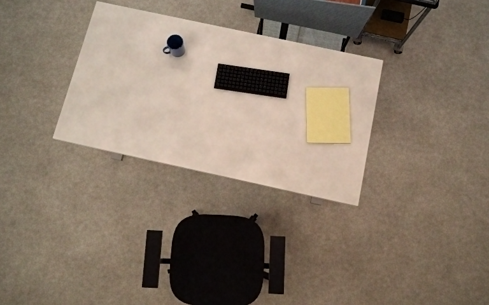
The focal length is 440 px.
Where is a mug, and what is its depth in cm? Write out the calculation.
Location: (174, 45)
Opposite edges: (166, 41), (185, 50)
Size in pixels = sqrt((185 - 166)^2 + (50 - 41)^2) = 21 px
Real size ≈ 10.0 cm
Depth = focal length * real size / size in pixels = 440 * 10.0 / 21 = 209.5 cm
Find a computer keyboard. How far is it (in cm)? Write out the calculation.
Location: (226, 77)
Opposite edges: (215, 75), (287, 86)
Size in pixels = sqrt((287 - 215)^2 + (86 - 75)^2) = 73 px
Real size ≈ 35.8 cm
Depth = focal length * real size / size in pixels = 440 * 35.8 / 73 = 215.8 cm
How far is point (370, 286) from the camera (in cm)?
269.1
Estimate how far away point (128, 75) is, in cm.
220.6
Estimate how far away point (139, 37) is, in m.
2.247
